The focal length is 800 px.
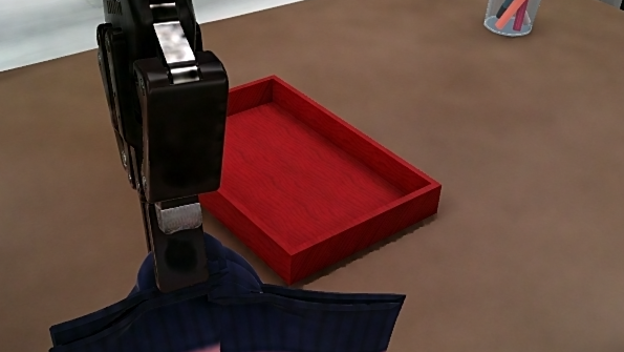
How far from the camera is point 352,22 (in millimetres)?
1325

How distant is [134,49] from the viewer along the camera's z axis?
282 millimetres

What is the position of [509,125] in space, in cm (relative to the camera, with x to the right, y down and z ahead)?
(26.3, -6.7, 107.3)

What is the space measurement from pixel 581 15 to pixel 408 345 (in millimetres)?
882

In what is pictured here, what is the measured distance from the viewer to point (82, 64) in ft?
3.751

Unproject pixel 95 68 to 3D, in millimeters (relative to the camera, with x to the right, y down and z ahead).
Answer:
(-308, -153, 1139)

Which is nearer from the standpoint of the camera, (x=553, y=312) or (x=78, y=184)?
(x=553, y=312)

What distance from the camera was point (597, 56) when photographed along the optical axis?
1.266 meters

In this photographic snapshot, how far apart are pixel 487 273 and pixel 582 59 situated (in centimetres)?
57.0

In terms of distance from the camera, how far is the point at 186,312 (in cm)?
34.8

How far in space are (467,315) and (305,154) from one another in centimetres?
30.7

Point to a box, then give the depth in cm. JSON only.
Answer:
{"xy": [345, 204], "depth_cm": 90.0}

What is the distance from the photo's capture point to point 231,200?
83.6 centimetres

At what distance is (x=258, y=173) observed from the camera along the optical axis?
37.02 inches

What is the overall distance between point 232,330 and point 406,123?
73.7 centimetres

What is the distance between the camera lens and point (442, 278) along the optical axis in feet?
2.662

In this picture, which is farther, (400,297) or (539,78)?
(539,78)
